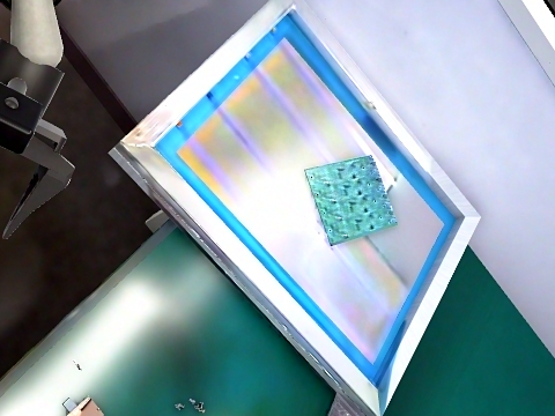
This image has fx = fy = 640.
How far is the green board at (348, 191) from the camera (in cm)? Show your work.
True span ≈ 11.9 cm
Edge pixels: (338, 161), (364, 235)
Span in pixels = √((364 − 338)² + (235 − 161)²) = 78 px
Depth = focal length × true span / span in pixels = 640 × 11.9 / 78 = 97.6 cm
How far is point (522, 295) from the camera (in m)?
1.157
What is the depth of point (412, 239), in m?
1.017
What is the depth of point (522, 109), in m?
0.956
